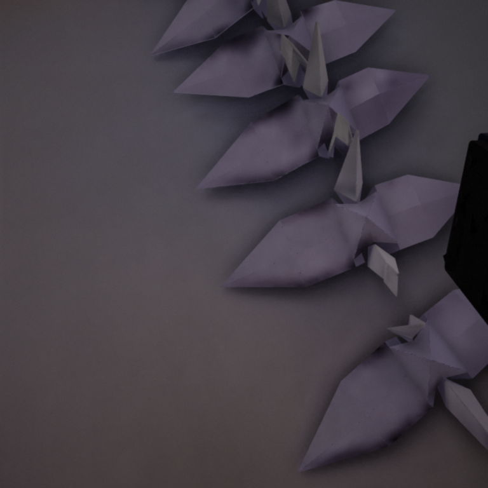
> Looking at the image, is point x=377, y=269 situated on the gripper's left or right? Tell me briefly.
Right, that's it.
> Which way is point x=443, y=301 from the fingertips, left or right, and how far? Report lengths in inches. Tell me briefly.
2.6 in right or so.
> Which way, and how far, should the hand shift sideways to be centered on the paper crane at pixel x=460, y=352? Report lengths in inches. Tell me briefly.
2.7 in right, more or less.
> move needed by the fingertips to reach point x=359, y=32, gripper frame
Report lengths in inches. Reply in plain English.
2.0 in right, 0.8 in up and 4.1 in forward to reach point x=359, y=32.
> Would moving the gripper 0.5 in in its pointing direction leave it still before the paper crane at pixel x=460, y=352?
Yes
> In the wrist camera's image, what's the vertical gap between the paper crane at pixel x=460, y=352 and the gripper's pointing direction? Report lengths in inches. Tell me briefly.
2.3 in down relative to the gripper axis.
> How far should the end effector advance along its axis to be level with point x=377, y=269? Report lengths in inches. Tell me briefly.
Close to 1.4 in.
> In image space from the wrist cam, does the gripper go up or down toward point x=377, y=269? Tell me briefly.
Down, toward point x=377, y=269.
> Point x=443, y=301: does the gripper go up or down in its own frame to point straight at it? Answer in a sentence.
In the gripper's frame, pointing straight at point x=443, y=301 requires the gripper to move down.
